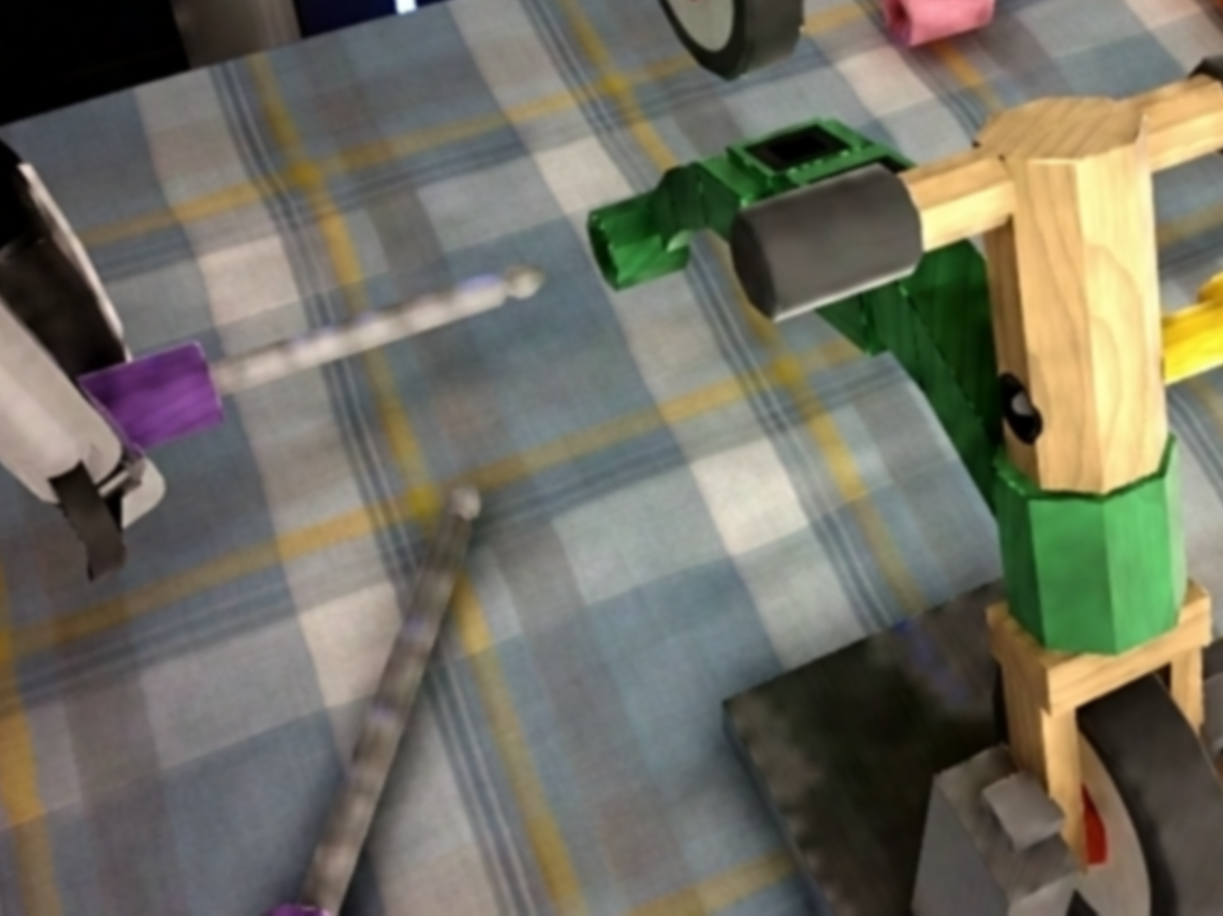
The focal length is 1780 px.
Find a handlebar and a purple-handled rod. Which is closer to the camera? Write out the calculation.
Handlebar: at (867, 224), depth ≈ 22.3 cm
Purple-handled rod: at (153, 415), depth ≈ 34.5 cm
Compare the depths: 22.3 < 34.5
Closer to the camera: handlebar
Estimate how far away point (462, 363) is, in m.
0.420
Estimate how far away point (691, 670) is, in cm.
37.1
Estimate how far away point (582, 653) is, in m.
0.372
